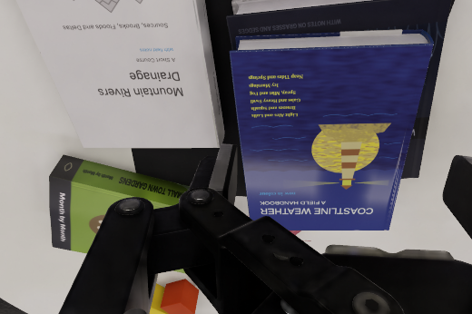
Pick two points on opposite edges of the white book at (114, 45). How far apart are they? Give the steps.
Real span: about 18.7 cm
Edge pixels: (41, 56), (209, 32)
Span in the image = sqrt((209 - 41)^2 + (56 - 32)^2) = 170 px
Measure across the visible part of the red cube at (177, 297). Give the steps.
Real span: about 6.9 cm
Edge pixels: (163, 294), (196, 302)
Span in the image = sqrt((196 - 163)^2 + (302 - 294)^2) = 34 px
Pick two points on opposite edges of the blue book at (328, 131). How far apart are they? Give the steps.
Real span: about 18.1 cm
Edge pixels: (239, 135), (412, 129)
Span in the image = sqrt((412 - 239)^2 + (135 - 129)^2) = 173 px
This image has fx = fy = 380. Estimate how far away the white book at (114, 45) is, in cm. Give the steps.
Distance = focal length * real span / span in the image = 380 * 18.7 / 170 = 41.8 cm
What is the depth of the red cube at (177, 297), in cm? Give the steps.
Distance = focal length * real span / span in the image = 380 * 6.9 / 34 = 77.1 cm
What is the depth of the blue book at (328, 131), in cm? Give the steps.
Distance = focal length * real span / span in the image = 380 * 18.1 / 173 = 39.8 cm
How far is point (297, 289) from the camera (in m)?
0.071
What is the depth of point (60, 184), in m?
0.528
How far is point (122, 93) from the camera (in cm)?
43.3
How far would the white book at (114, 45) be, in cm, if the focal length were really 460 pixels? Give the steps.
Distance = focal length * real span / span in the image = 460 * 18.7 / 170 = 50.6 cm
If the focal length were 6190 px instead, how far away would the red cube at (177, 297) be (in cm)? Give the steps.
Distance = focal length * real span / span in the image = 6190 * 6.9 / 34 = 1256.2 cm
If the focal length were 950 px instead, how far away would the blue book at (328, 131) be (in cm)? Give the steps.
Distance = focal length * real span / span in the image = 950 * 18.1 / 173 = 99.4 cm
